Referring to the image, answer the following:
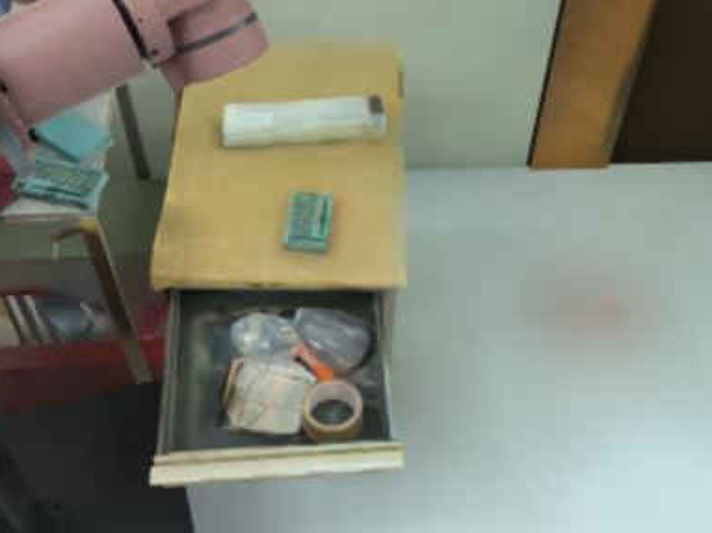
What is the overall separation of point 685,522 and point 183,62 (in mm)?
1488

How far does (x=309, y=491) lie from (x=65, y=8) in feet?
4.287

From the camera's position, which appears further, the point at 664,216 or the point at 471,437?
the point at 664,216

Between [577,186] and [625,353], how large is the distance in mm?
540

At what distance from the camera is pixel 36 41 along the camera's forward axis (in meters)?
0.771

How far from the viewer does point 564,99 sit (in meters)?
2.297

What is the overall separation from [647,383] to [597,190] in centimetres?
60.8

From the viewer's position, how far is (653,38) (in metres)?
2.185

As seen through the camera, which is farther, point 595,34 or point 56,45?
point 595,34

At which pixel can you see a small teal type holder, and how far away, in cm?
[303, 214], 152.7 cm

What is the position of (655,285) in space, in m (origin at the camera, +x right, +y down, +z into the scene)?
(0.741, 0.046, 2.248)

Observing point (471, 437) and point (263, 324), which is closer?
point (263, 324)

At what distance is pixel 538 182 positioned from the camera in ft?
8.069

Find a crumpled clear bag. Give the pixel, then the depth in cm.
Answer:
[263, 338], 150.6 cm

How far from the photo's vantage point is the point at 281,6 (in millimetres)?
2048

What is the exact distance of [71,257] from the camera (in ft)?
5.731

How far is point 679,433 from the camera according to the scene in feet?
6.516

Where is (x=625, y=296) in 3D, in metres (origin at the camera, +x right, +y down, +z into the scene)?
(0.659, 0.073, 2.223)

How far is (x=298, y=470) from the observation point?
1310mm
